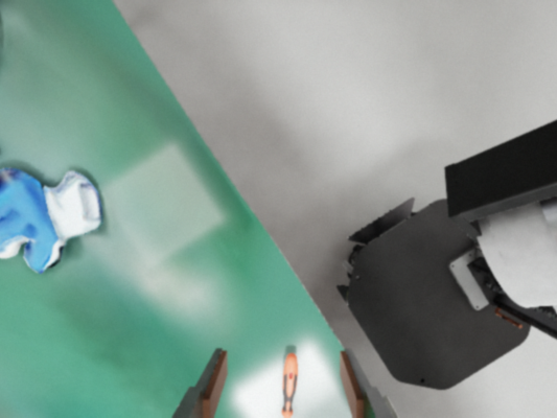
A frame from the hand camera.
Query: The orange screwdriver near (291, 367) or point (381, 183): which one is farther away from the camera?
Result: Point (381, 183), it's more distant.
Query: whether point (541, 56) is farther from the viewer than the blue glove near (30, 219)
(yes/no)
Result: yes
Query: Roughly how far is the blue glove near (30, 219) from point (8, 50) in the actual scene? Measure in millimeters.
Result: roughly 260mm
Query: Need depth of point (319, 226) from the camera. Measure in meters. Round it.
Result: 1.31m or so.
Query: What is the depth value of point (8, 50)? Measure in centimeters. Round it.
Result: Somewhere near 52cm.
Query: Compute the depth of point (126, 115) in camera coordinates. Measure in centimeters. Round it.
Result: 53cm, roughly.
